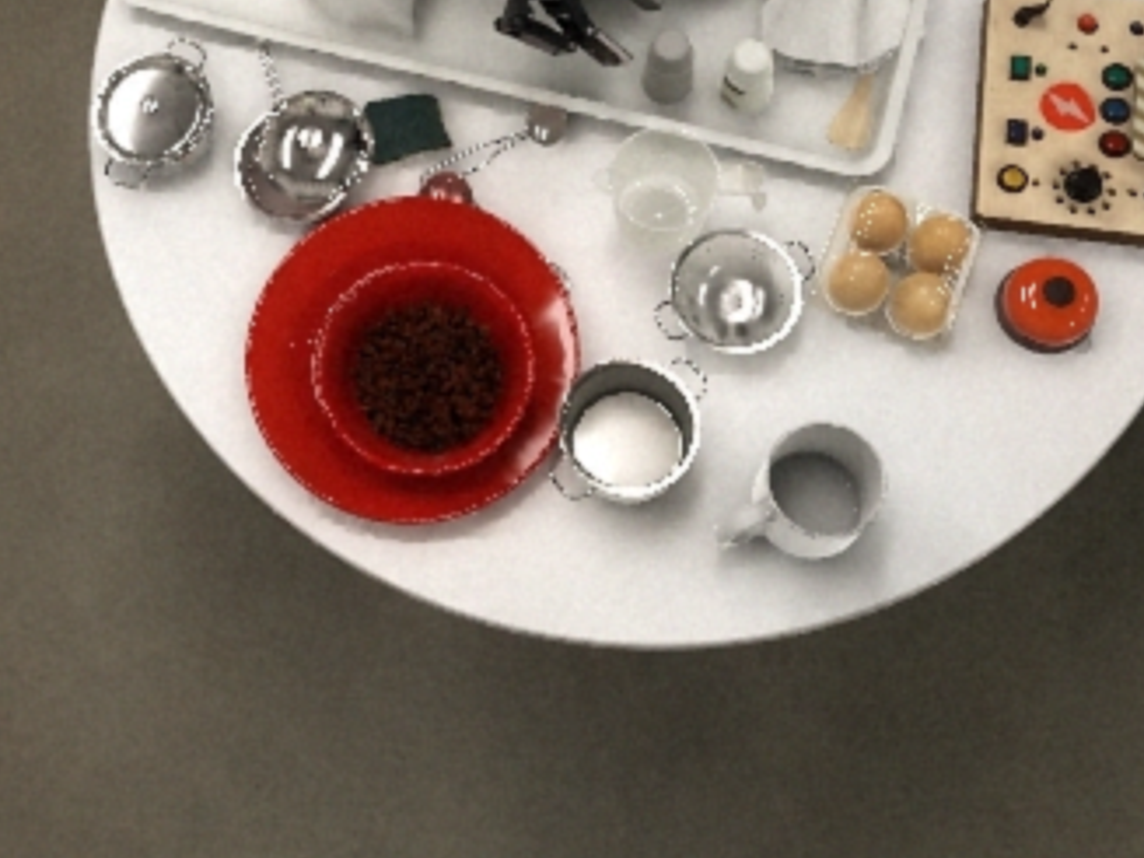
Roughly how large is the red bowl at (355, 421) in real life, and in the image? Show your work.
Physical span ~ 16.3 cm
Endpoints: (315, 369), (534, 369)
Span in pixels = 534 - 315 = 219 px
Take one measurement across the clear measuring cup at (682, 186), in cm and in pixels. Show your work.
Physical span ~ 8.4 cm
Endpoints: (654, 126), (702, 227)
Span in pixels = sqrt((702 - 654)**2 + (227 - 126)**2) = 112 px
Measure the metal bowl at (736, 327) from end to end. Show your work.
Physical span ~ 9.7 cm
Endpoints: (671, 274), (800, 307)
Span in pixels = sqrt((800 - 671)**2 + (307 - 274)**2) = 133 px
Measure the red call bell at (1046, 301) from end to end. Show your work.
Physical span ~ 7.2 cm
Endpoints: (1046, 255), (1046, 352)
Span in pixels = 352 - 255 = 97 px
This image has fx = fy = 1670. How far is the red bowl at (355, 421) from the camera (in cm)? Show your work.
Depth = focal length * physical span / span in pixels = 1670 * 16.3 / 219 = 124.3 cm
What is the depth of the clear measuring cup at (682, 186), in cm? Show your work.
Depth = focal length * physical span / span in pixels = 1670 * 8.4 / 112 = 125.2 cm
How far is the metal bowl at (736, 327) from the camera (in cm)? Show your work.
Depth = focal length * physical span / span in pixels = 1670 * 9.7 / 133 = 121.8 cm
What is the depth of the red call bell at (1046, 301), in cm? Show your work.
Depth = focal length * physical span / span in pixels = 1670 * 7.2 / 97 = 124.0 cm
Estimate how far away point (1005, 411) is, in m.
1.23
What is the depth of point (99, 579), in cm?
201.8
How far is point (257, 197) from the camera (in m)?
1.36
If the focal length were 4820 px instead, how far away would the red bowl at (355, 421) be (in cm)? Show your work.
Depth = focal length * physical span / span in pixels = 4820 * 16.3 / 219 = 358.7 cm
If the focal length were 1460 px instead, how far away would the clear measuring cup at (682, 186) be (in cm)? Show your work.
Depth = focal length * physical span / span in pixels = 1460 * 8.4 / 112 = 109.5 cm
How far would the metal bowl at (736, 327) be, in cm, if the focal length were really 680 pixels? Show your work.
Depth = focal length * physical span / span in pixels = 680 * 9.7 / 133 = 49.6 cm
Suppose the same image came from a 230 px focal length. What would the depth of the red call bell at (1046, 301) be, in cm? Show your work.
Depth = focal length * physical span / span in pixels = 230 * 7.2 / 97 = 17.1 cm
